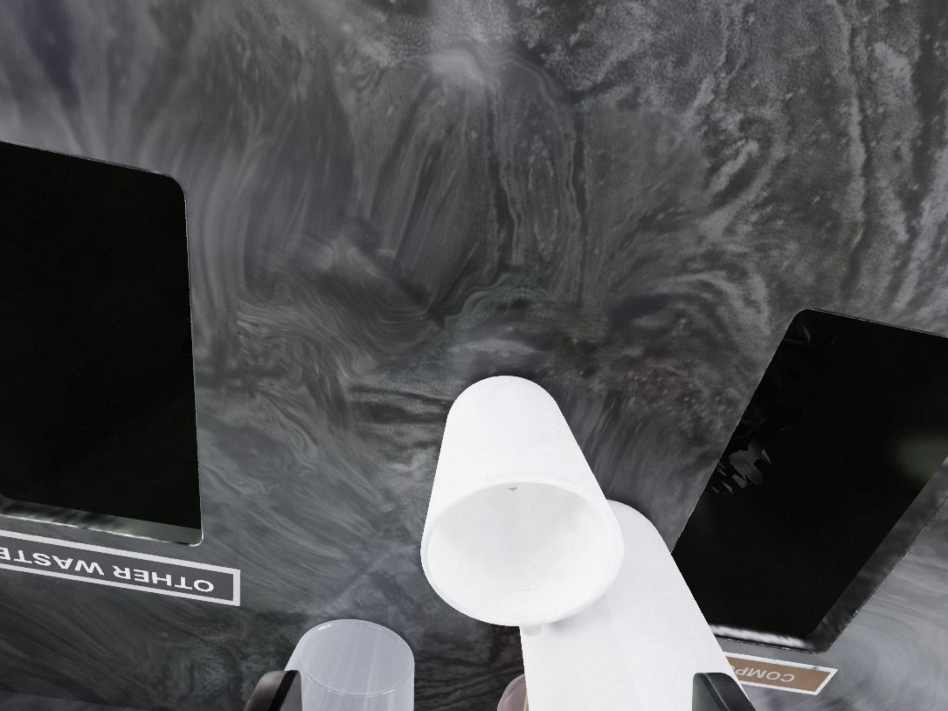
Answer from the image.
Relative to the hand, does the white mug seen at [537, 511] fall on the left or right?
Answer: Right
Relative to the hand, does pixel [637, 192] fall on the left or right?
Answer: Right
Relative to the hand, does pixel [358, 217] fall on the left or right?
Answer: Left
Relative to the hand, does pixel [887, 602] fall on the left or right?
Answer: Right
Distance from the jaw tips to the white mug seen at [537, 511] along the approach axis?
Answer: Around 9.0 cm
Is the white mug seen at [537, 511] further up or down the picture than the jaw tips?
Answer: Up
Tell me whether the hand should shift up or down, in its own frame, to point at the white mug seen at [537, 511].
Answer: Down
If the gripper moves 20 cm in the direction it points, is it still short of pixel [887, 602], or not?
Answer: Nope
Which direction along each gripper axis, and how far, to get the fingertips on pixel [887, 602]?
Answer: Right: 27.8 cm, down: 11.4 cm and forward: 15.1 cm
